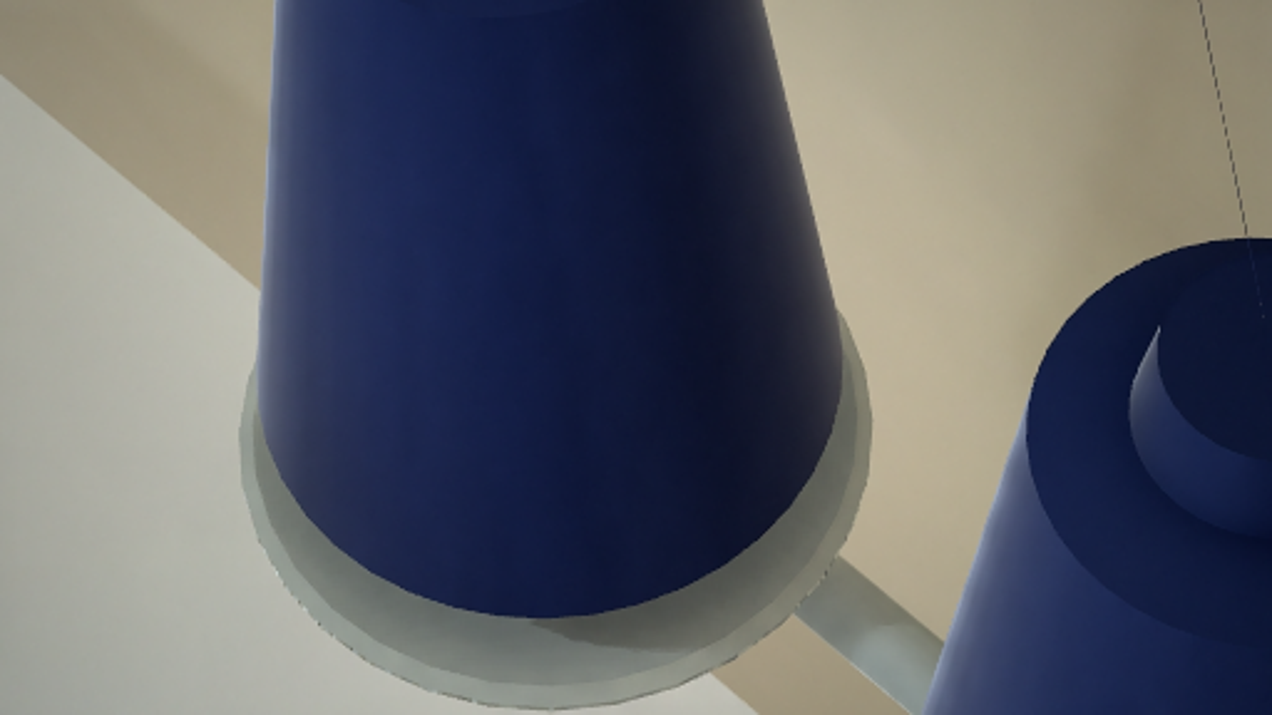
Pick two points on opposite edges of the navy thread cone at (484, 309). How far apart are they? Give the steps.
Actual size ~ 7.2 cm
Endpoints: (258, 309), (837, 309)
Size in pixels = 837 - 258 = 579 px
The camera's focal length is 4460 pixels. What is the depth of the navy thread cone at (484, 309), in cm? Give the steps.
Depth = focal length * actual size / size in pixels = 4460 * 7.2 / 579 = 55.5 cm
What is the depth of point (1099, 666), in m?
0.444
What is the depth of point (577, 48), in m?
0.480
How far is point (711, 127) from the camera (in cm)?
50.3
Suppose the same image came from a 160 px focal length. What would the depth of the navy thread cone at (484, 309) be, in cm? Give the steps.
Depth = focal length * actual size / size in pixels = 160 * 7.2 / 579 = 2.0 cm
